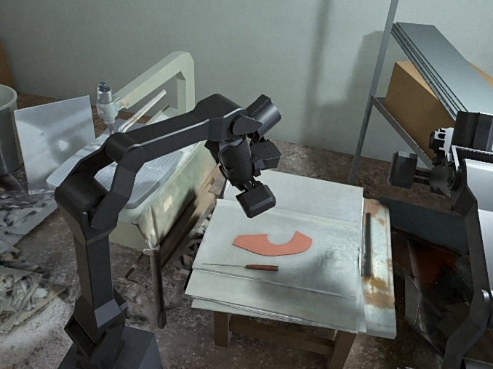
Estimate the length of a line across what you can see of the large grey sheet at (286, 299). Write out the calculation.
Real size ≈ 34.9 cm
Opposite edges: (189, 280), (355, 313)
Size in pixels = √((355 − 189)² + (313 − 280)²) = 169 px
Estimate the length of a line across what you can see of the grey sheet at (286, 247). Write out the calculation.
Real size ≈ 35.0 cm
Opposite edges: (205, 233), (356, 260)
Size in pixels = √((356 − 205)² + (260 − 233)²) = 153 px
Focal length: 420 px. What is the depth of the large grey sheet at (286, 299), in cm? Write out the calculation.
Distance from the camera = focal length × real size / size in pixels = 420 × 34.9 / 169 = 86.7 cm
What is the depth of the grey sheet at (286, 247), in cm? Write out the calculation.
Distance from the camera = focal length × real size / size in pixels = 420 × 35.0 / 153 = 96.1 cm
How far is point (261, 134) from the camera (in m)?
0.77
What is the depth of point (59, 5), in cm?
198.5
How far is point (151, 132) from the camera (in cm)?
59.5
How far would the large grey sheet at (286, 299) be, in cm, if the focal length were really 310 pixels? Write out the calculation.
Distance from the camera = focal length × real size / size in pixels = 310 × 34.9 / 169 = 64.0 cm
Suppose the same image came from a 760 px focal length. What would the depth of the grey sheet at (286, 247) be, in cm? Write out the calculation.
Distance from the camera = focal length × real size / size in pixels = 760 × 35.0 / 153 = 173.9 cm
